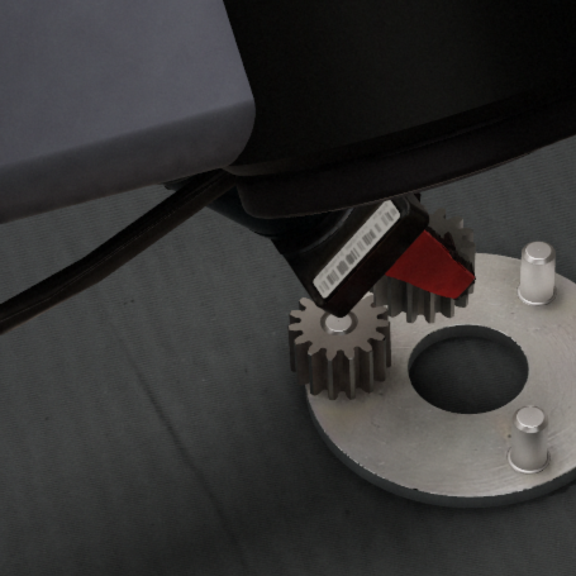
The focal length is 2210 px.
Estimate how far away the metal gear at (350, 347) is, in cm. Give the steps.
Real size ≈ 4.3 cm
Edges: (288, 350), (391, 346)
Size in pixels = √((391 - 288)² + (350 - 346)²) = 103 px
Distance = focal length · real size / size in pixels = 2210 · 4.3 / 103 = 92.3 cm
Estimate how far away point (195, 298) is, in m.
0.97
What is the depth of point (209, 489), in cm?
89.6
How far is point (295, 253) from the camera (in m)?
0.80
